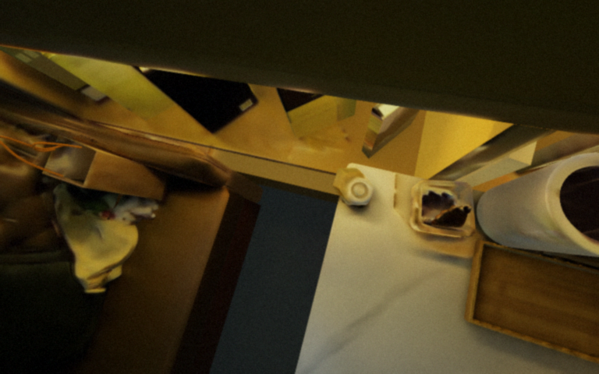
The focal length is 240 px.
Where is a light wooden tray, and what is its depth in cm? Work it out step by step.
Location: (508, 280)
Edges: (527, 341), (548, 257)
Apparent size = sqrt((548 - 527)**2 + (341 - 257)**2) = 87 px
Actual size ~ 14.1 cm
Distance = focal length * actual size / apparent size = 240 * 14.1 / 87 = 38.9 cm
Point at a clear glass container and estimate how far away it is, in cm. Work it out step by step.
Location: (451, 209)
Edges: (442, 234), (444, 180)
Apparent size = sqrt((444 - 442)**2 + (234 - 180)**2) = 54 px
Actual size ~ 9.8 cm
Distance = focal length * actual size / apparent size = 240 * 9.8 / 54 = 43.6 cm
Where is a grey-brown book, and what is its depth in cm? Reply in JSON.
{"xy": [402, 117], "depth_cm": 49.5}
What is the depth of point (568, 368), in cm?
37.9
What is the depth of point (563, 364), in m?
0.380
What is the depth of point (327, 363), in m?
0.431
